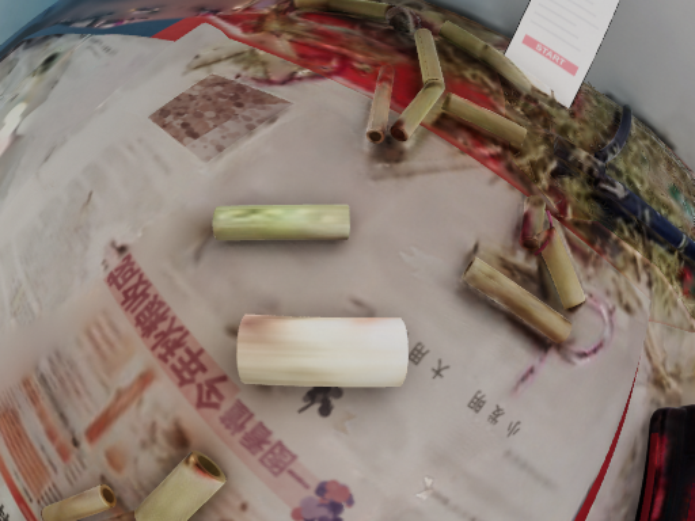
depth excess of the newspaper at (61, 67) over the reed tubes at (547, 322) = 9.0 cm
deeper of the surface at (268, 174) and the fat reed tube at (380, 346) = the surface at (268, 174)
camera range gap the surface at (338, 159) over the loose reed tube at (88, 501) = 9.9 cm
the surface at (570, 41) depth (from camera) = 22.1 cm
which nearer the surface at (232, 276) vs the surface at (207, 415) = the surface at (207, 415)
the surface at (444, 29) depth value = 24.6 cm
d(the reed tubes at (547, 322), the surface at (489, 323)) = 3.2 cm
